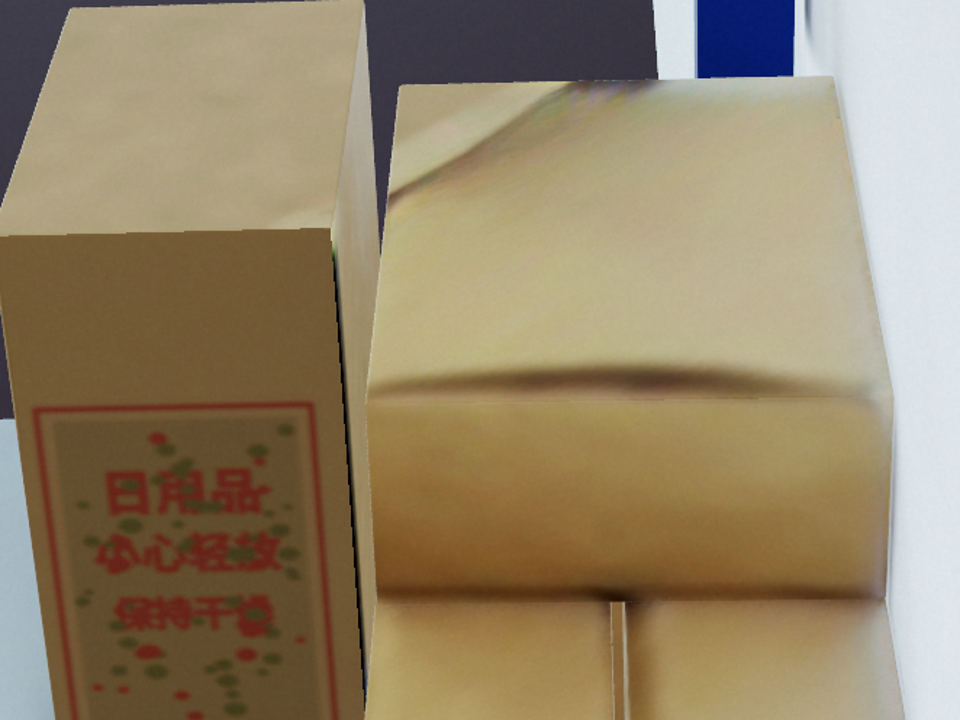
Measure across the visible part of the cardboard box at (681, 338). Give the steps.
Physical span ≈ 12.0 cm
Edge pixels: (371, 343), (883, 336)
Span in pixels = √((883 - 371)² + (343 - 336)²) = 512 px
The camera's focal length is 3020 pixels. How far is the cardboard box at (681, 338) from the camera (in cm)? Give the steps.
Distance = focal length × physical span / span in pixels = 3020 × 12.0 / 512 = 70.8 cm
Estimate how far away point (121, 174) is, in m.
0.817
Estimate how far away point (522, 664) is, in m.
0.693
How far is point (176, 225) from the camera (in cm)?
78.9
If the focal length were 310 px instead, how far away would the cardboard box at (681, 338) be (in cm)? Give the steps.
Distance = focal length × physical span / span in pixels = 310 × 12.0 / 512 = 7.3 cm
